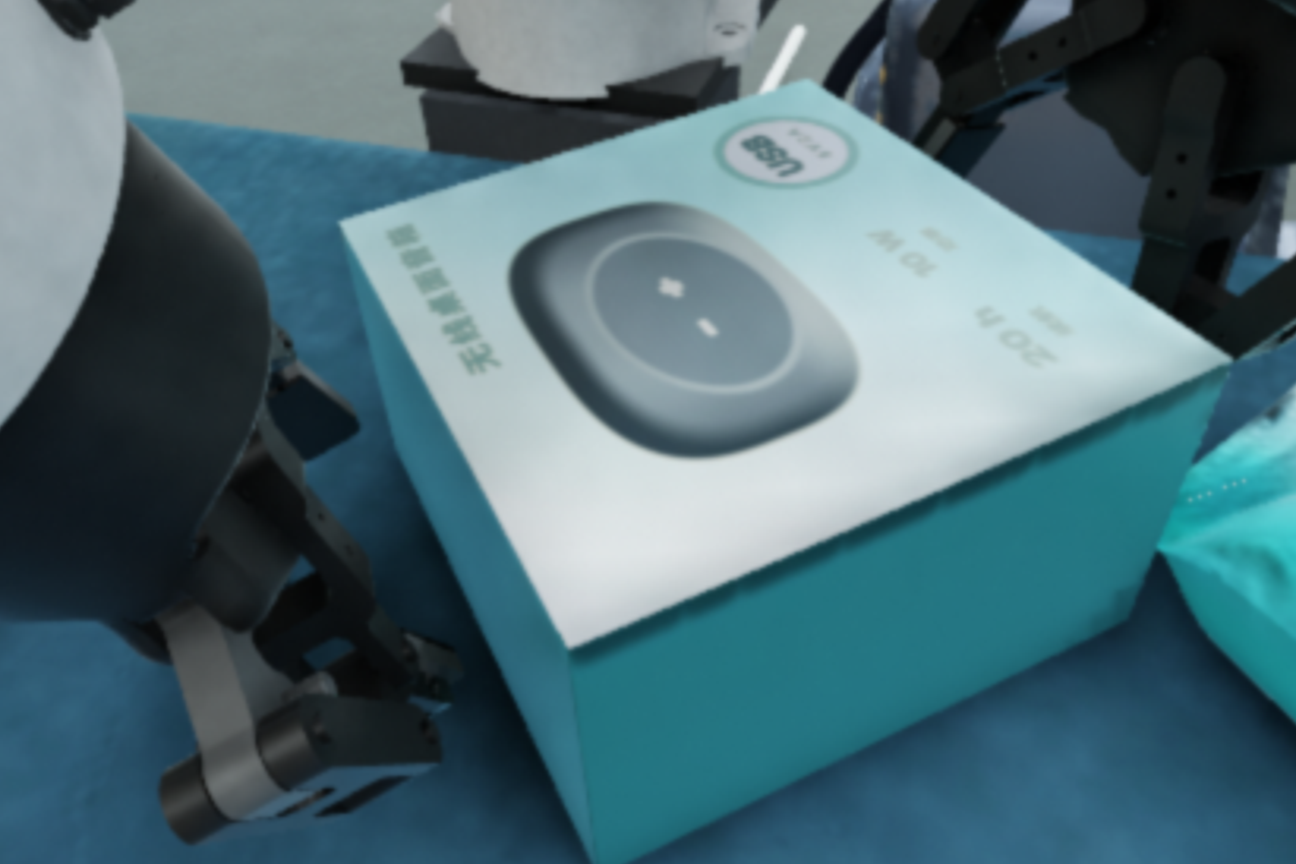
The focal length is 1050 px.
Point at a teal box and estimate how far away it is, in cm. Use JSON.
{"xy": [711, 446], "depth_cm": 22.2}
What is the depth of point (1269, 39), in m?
0.240
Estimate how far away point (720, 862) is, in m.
0.250
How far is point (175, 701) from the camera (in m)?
0.297
